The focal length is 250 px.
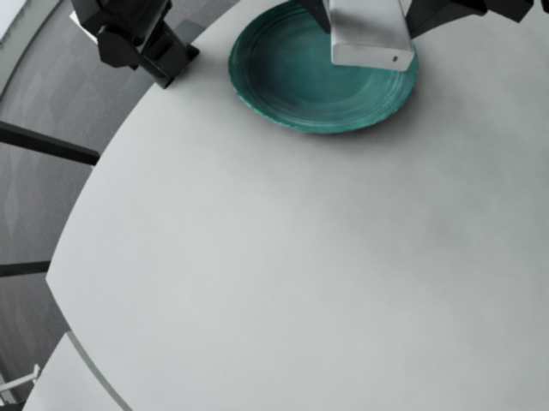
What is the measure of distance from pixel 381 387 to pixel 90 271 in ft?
1.234

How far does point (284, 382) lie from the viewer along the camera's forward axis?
201mm

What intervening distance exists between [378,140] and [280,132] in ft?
0.293

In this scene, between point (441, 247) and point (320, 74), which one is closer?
point (441, 247)

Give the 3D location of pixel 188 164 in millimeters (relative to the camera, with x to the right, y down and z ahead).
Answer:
(-87, -41, 236)

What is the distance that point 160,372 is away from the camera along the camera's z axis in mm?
229

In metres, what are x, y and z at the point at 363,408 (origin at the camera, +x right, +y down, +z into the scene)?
(0.092, 0.212, 0.181)

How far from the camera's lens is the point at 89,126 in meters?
1.285

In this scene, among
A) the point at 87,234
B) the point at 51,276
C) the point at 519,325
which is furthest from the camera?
the point at 51,276

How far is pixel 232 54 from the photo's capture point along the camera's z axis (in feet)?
0.690

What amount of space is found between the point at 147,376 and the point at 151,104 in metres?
0.345

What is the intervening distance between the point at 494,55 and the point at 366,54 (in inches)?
8.78

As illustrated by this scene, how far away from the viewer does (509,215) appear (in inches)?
6.52

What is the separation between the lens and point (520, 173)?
0.538 ft

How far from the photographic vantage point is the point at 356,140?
20.4 centimetres

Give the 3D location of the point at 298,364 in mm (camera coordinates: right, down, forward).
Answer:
(23, 152, 200)

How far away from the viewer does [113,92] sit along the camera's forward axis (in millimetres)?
1257

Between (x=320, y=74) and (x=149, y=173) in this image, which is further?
(x=149, y=173)

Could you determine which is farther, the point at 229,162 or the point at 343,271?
the point at 229,162

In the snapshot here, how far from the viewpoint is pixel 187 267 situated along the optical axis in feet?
0.749

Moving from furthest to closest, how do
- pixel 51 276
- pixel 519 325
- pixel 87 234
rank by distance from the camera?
1. pixel 51 276
2. pixel 87 234
3. pixel 519 325

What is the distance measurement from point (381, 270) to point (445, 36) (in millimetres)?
275

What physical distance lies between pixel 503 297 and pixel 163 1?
0.444 metres
